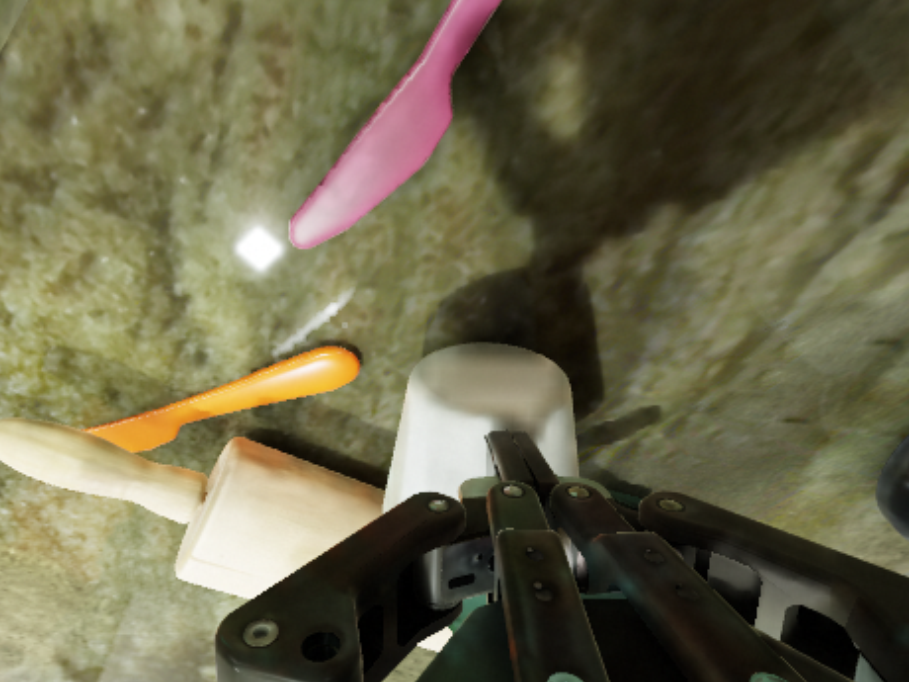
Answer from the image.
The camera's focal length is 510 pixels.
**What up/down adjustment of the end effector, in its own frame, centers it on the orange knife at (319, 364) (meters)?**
Up 0.017 m

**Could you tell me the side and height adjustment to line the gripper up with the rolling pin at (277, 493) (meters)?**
Left 0.085 m and down 0.036 m

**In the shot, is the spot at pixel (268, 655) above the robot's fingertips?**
No

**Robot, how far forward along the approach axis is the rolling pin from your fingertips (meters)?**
Approx. 0.041 m

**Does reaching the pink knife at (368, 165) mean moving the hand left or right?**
Left

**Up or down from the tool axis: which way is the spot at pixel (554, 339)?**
Up

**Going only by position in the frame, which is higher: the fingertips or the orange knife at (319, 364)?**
The orange knife at (319, 364)

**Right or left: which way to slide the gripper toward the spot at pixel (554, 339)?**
Right

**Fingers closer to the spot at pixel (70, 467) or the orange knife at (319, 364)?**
The orange knife at (319, 364)

